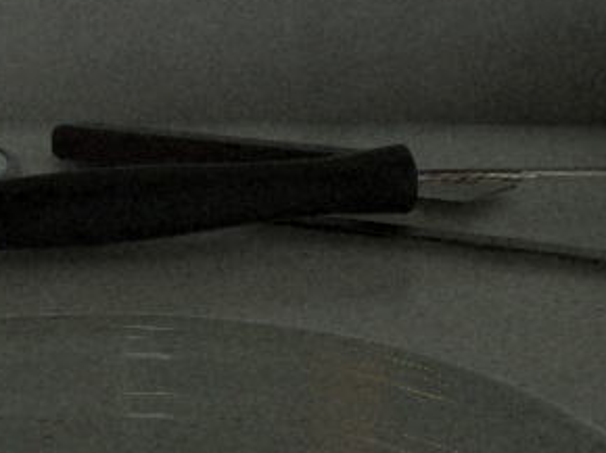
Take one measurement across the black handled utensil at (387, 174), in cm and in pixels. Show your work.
Actual size: about 2.1 cm
Opposite edges: (385, 146), (391, 215)
Size in pixels = sqrt((391 - 385)^2 + (215 - 146)^2) = 69 px
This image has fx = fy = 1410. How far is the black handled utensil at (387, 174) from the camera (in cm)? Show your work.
Distance from the camera = focal length * actual size / size in pixels = 1410 * 2.1 / 69 = 42.9 cm
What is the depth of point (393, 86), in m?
0.623
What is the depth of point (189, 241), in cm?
42.5
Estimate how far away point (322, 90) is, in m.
0.626
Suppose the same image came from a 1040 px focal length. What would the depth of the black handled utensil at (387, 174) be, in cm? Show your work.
Distance from the camera = focal length * actual size / size in pixels = 1040 * 2.1 / 69 = 31.7 cm
